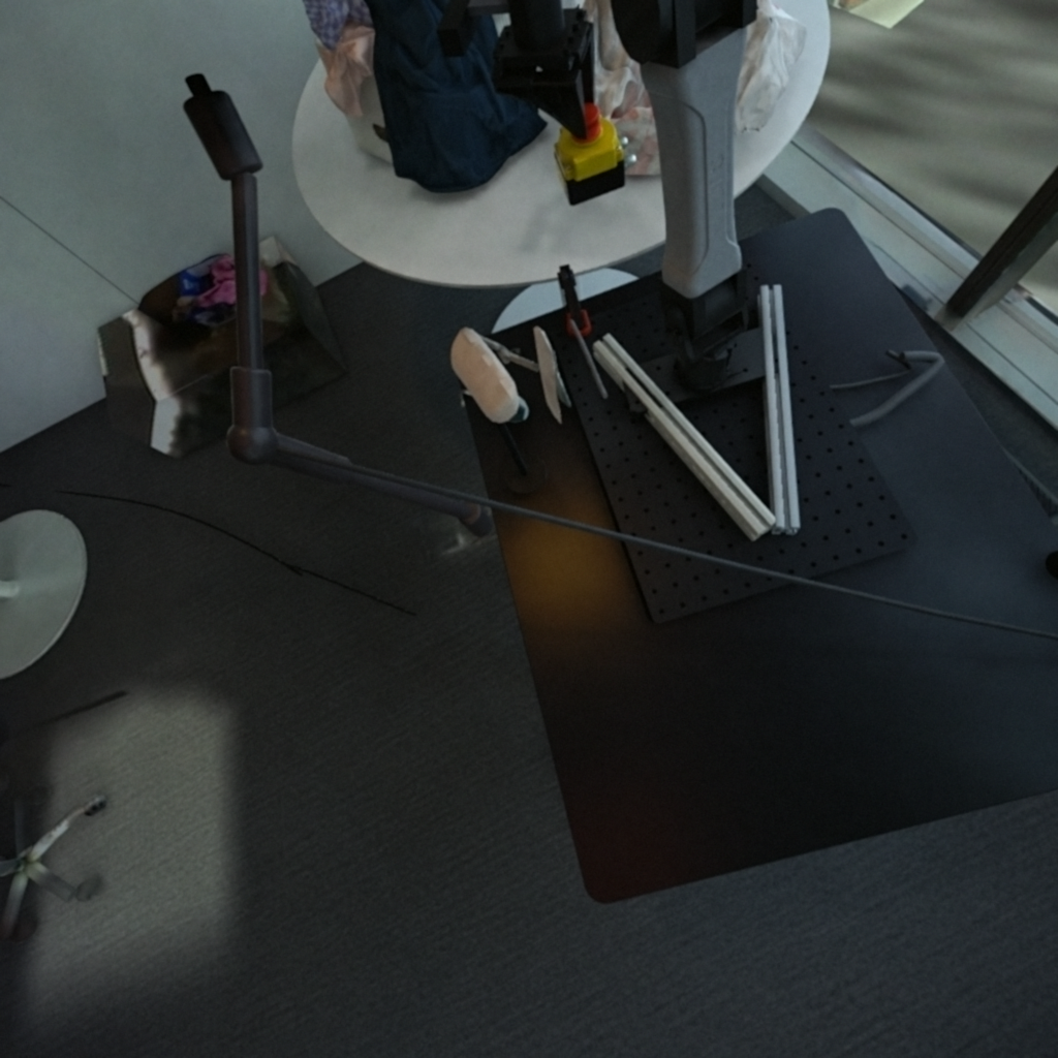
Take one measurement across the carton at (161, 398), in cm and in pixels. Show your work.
Actual size: about 42.0 cm
Endpoints: (156, 448), (169, 328)
Apparent size = sqrt((169 - 156)^2 + (448 - 328)^2) = 121 px
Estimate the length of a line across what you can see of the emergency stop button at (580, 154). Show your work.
Actual size: about 10.0 cm
Endpoints: (555, 165), (623, 137)
Apparent size = sqrt((623 - 555)^2 + (165 - 137)^2) = 74 px
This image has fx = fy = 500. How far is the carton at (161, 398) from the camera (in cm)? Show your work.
Distance = focal length * actual size / apparent size = 500 * 42.0 / 121 = 173.6 cm
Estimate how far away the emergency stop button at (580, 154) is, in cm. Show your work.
Distance = focal length * actual size / apparent size = 500 * 10.0 / 74 = 67.6 cm
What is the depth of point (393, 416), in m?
1.79
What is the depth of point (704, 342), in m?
0.59
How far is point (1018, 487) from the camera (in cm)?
57.1
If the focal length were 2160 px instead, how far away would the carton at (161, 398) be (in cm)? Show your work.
Distance = focal length * actual size / apparent size = 2160 * 42.0 / 121 = 749.8 cm
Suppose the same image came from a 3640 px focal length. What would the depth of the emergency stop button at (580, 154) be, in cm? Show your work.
Distance = focal length * actual size / apparent size = 3640 * 10.0 / 74 = 491.9 cm
